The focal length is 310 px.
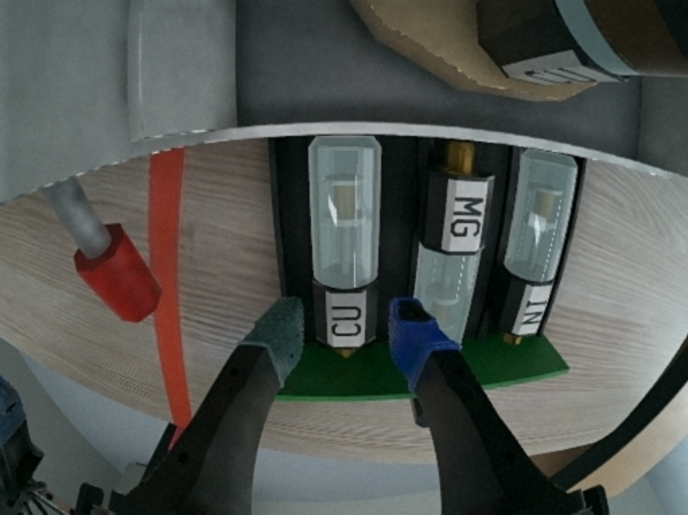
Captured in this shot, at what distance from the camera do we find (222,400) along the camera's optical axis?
7.0 cm

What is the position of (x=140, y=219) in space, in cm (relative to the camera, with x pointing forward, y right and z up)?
(14.8, -11.4, 2.1)

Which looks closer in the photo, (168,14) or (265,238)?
(168,14)

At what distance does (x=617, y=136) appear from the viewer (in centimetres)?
8.3

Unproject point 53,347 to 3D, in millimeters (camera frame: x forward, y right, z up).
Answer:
(194, -277, -86)

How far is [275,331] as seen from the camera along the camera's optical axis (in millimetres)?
93

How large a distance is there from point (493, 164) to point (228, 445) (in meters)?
0.15

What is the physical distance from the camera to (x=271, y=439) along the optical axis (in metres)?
0.23

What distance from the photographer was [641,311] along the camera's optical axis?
0.18 metres

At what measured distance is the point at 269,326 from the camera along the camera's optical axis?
9.4 cm

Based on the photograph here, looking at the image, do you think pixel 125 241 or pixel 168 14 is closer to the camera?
pixel 168 14

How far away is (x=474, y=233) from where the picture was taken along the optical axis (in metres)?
0.11

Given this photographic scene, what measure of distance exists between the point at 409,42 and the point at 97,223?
0.08 m

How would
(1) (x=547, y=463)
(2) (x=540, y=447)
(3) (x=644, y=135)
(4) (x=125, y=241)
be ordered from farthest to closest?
1. (1) (x=547, y=463)
2. (2) (x=540, y=447)
3. (3) (x=644, y=135)
4. (4) (x=125, y=241)

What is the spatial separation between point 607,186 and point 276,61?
0.643 ft

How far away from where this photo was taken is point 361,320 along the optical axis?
0.13 m

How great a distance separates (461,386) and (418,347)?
0.02 meters
